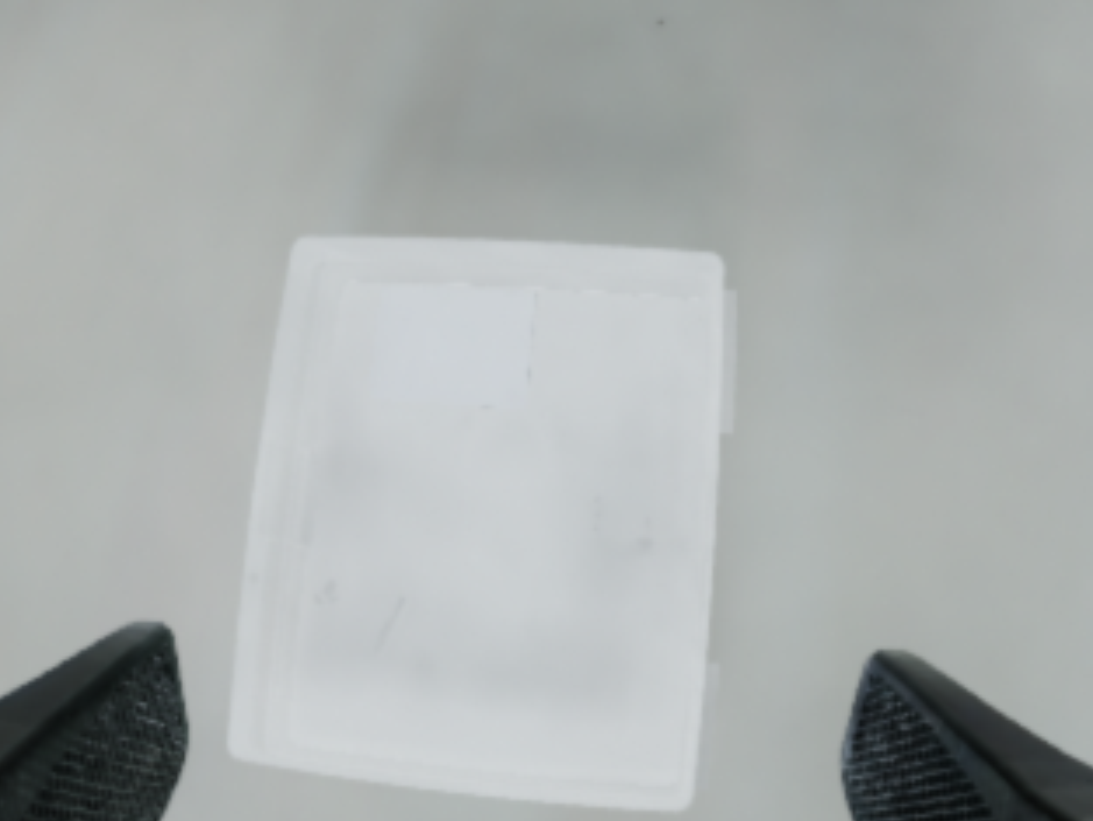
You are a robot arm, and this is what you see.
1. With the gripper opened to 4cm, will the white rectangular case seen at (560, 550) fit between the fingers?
No
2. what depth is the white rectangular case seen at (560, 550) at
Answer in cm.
16.2cm
